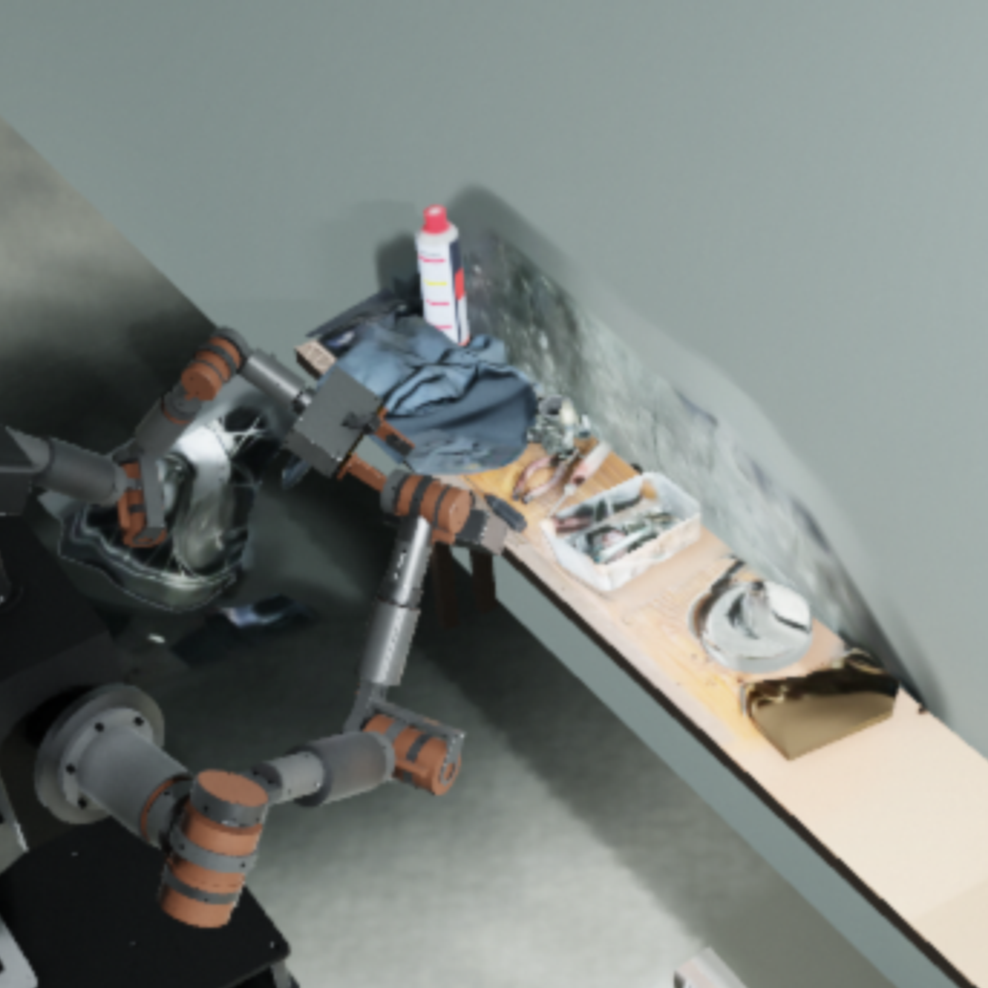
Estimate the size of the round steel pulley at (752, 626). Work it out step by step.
True span: about 14.5 cm
Edges: (700, 626), (811, 626)
Apparent span = 811 - 700 = 111 px
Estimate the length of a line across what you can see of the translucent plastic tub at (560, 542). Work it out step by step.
True span: about 21.3 cm
Edges: (559, 562), (693, 500)
Apparent span = sqrt((693 - 559)^2 + (562 - 500)^2) = 148 px
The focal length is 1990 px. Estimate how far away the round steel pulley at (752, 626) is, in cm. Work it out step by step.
Distance from the camera = focal length * true span / apparent span = 1990 * 14.5 / 111 = 260.0 cm
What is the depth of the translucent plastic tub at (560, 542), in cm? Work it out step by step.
Distance from the camera = focal length * true span / apparent span = 1990 * 21.3 / 148 = 286.4 cm
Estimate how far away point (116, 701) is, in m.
2.282
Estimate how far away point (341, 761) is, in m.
2.297
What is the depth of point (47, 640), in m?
2.318
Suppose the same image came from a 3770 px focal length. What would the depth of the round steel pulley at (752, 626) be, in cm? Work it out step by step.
Distance from the camera = focal length * true span / apparent span = 3770 * 14.5 / 111 = 492.5 cm
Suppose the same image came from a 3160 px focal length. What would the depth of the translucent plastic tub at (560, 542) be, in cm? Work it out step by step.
Distance from the camera = focal length * true span / apparent span = 3160 * 21.3 / 148 = 454.8 cm
